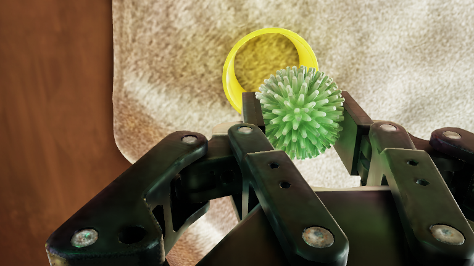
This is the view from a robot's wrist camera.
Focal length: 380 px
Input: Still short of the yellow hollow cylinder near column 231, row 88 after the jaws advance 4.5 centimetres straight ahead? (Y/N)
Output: Y
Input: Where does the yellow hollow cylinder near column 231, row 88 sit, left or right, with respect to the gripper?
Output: left
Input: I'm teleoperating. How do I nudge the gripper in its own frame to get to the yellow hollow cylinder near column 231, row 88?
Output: left 2.6 centimetres, down 1.5 centimetres, forward 7.4 centimetres
